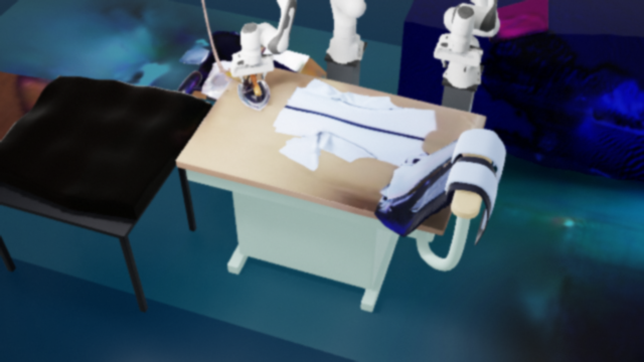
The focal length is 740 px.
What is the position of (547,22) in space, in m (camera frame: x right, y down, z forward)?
(1.233, -0.865, 4.033)

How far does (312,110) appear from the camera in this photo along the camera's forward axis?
349.9cm

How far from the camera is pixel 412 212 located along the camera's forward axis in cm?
299.2

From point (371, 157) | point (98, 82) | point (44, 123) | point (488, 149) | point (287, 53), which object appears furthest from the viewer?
point (287, 53)

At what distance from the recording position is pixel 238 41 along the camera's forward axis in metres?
4.26

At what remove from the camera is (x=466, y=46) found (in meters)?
3.10

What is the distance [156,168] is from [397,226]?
112.3 cm

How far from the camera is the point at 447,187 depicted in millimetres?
2722

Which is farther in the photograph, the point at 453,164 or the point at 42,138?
the point at 42,138

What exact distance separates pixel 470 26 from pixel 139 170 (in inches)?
61.17

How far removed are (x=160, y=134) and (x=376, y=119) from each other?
39.83 inches

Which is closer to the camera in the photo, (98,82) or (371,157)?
(371,157)

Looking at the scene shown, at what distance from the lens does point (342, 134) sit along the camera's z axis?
11.087 feet

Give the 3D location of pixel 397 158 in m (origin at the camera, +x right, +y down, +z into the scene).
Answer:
(0.336, -0.100, 3.270)

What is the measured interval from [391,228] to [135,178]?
3.770ft

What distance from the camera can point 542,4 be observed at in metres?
4.16

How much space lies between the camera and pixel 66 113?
11.693 ft
